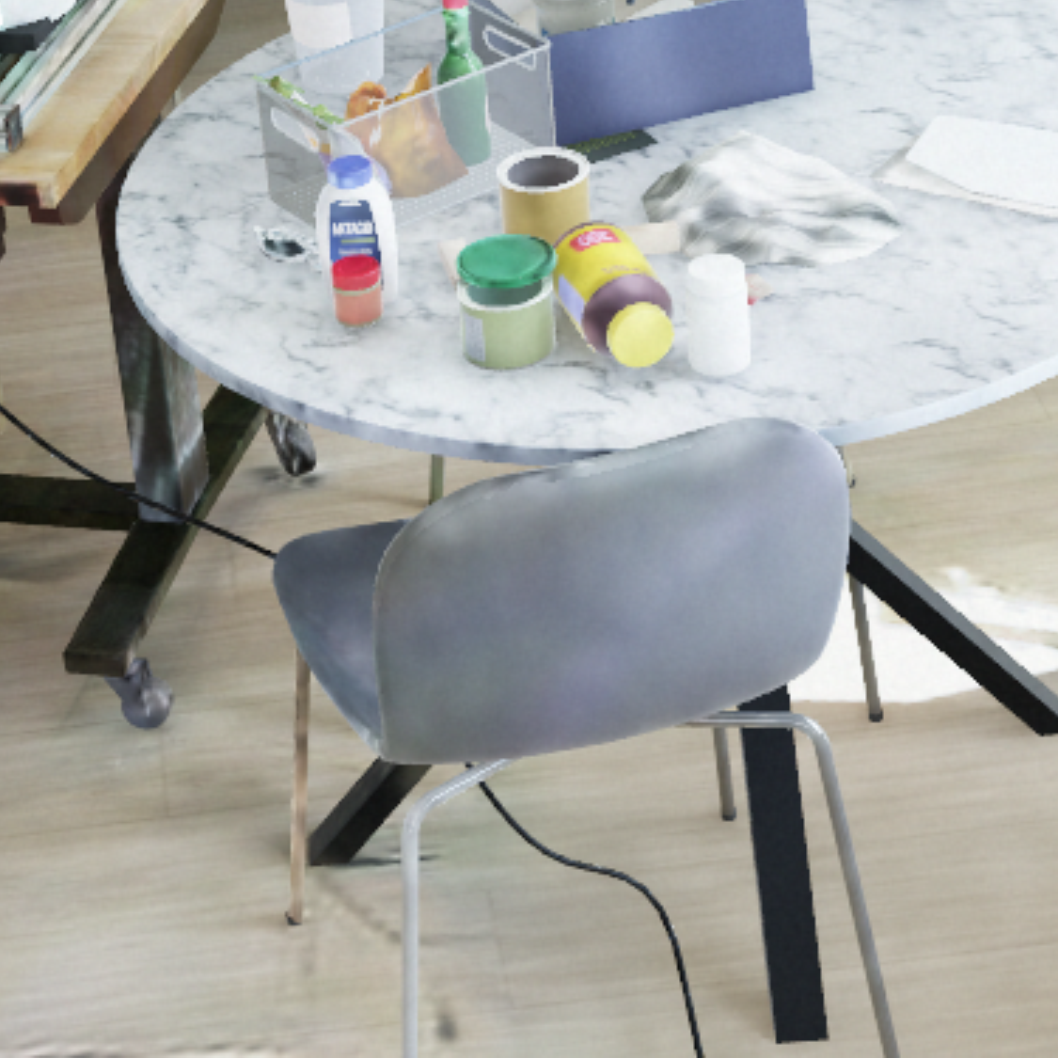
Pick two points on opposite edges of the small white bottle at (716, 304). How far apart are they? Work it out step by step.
Real size ≈ 10.3 cm
Opposite edges: (713, 254), (721, 374)
Size in the image = √((721 - 713)² + (374 - 254)²) = 120 px
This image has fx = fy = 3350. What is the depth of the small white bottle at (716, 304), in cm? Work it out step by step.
Distance = focal length × real size / size in the image = 3350 × 10.3 / 120 = 287.5 cm
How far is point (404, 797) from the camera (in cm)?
350.7
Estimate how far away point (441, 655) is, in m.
2.771
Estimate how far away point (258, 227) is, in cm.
315.7
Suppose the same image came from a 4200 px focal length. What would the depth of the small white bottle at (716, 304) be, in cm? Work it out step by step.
Distance = focal length × real size / size in the image = 4200 × 10.3 / 120 = 360.5 cm
